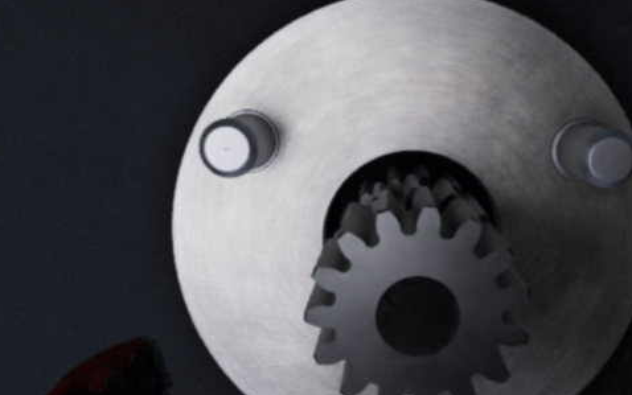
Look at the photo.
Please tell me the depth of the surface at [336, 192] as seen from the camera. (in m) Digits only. 0.192
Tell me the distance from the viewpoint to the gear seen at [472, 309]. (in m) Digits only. 0.123
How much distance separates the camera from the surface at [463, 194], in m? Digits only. 0.193
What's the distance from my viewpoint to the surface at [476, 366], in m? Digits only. 0.124
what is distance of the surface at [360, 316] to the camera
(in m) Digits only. 0.125
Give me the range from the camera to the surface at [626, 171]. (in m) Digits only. 0.157
